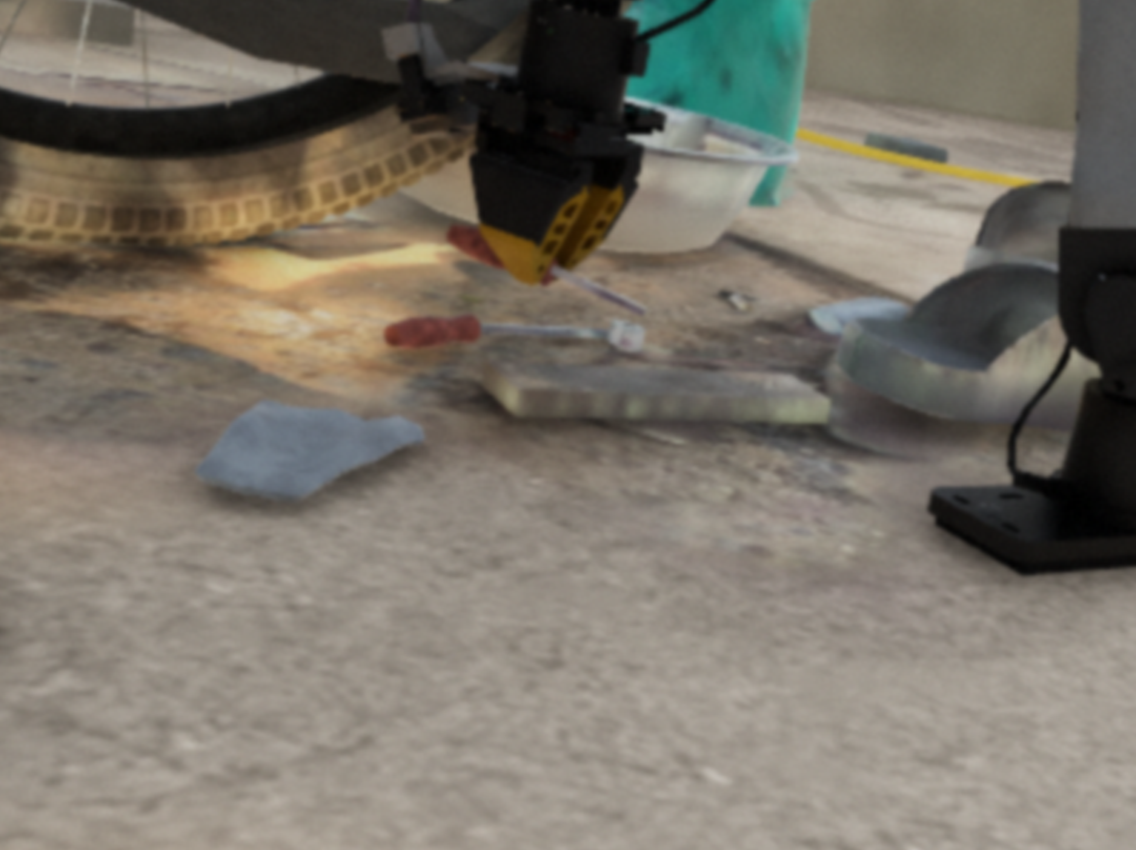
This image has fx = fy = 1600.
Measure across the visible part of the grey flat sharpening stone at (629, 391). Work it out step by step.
Actual size ≈ 19.4 cm
Edges: (484, 388), (823, 396)
Size in pixels = √((823 - 484)² + (396 - 388)²) = 339 px
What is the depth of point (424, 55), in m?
0.842
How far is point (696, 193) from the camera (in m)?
1.214
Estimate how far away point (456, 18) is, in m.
1.042
